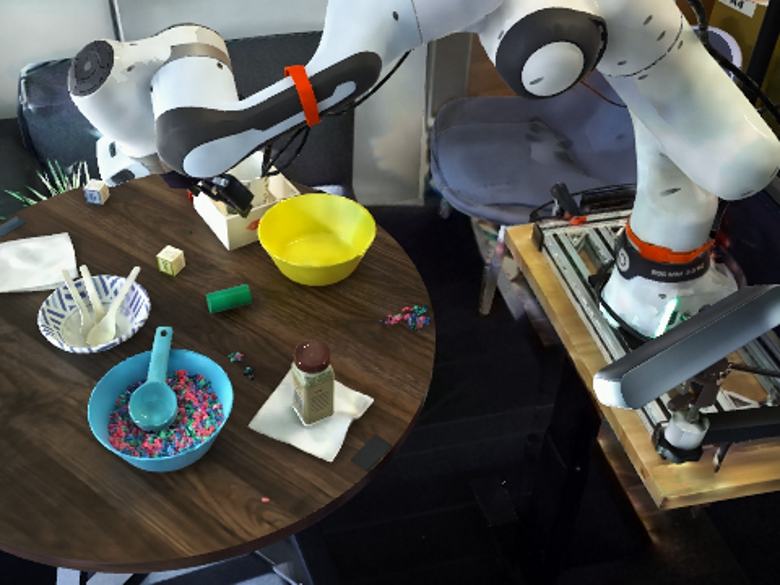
Straight-line distance, the yellow bowl at (x=304, y=242) to the blue scoop at (x=143, y=405)? (Unit: m) Answer: 0.41
Looking at this photo, is the blue bowl at (x=135, y=372) or the yellow bowl at (x=304, y=242) farther from where the picture was taken? Answer: yellow bowl
How about the yellow bowl at (x=304, y=242), does it exceed 0.4 m across? Answer: No.
